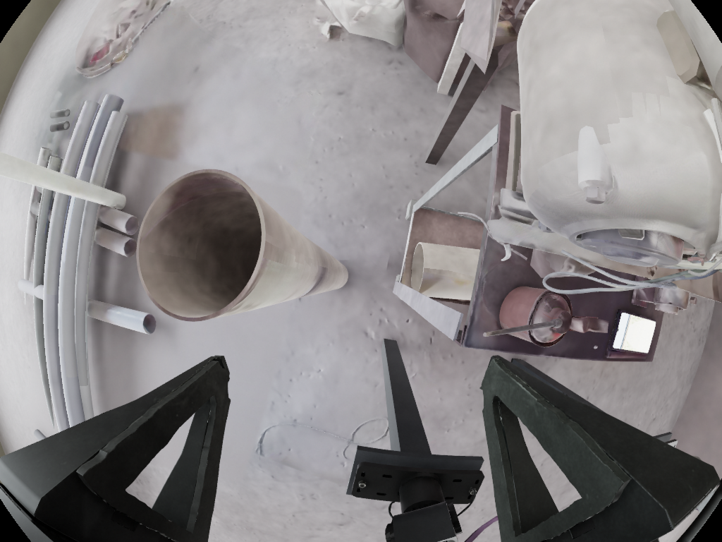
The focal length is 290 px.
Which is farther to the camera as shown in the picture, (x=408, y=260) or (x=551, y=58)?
(x=408, y=260)

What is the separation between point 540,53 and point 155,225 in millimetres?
306

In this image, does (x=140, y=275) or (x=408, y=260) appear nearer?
(x=140, y=275)

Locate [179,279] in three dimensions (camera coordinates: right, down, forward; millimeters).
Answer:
(-160, 8, 226)

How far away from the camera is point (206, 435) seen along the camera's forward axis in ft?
0.245

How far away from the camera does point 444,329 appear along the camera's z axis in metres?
0.505

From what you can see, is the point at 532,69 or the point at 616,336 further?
the point at 616,336

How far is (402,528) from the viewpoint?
0.241 meters

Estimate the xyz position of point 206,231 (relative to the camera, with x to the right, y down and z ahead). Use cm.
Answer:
(-16.1, -4.1, 27.7)

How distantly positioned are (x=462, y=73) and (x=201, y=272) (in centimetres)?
135.2

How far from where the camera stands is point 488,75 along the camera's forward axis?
1.775 ft

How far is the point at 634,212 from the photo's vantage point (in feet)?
0.342

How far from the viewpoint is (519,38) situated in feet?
0.527

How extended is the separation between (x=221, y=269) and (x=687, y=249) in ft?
1.430

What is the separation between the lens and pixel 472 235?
113.9 cm

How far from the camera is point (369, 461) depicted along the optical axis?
0.387 m

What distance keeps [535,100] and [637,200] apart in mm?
89

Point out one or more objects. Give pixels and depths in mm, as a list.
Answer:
- grey pipe (118, 318): 1243 mm
- large beige pipe (213, 270): 306 mm
- mobile phone (623, 336): 389 mm
